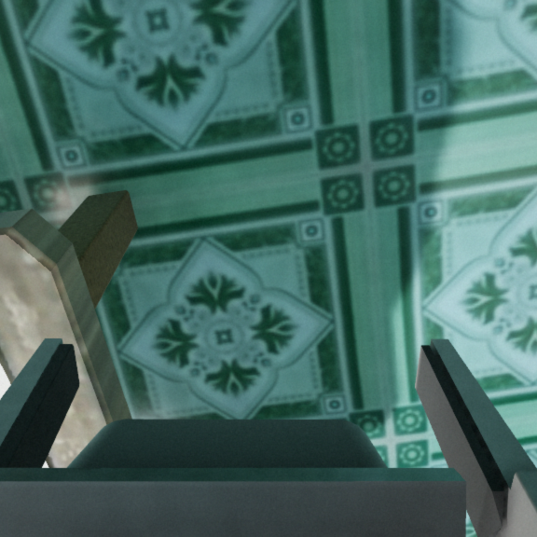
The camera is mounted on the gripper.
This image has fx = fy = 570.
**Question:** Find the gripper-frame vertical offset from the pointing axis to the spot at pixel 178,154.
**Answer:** down: 43 mm

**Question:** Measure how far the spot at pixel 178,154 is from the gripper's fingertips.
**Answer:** 395 mm

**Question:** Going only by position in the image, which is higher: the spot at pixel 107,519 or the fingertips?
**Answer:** the fingertips

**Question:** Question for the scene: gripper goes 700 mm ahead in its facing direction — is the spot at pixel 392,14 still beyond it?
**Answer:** no

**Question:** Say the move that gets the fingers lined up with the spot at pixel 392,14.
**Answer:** right: 114 mm and up: 71 mm

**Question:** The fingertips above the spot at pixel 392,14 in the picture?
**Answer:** no

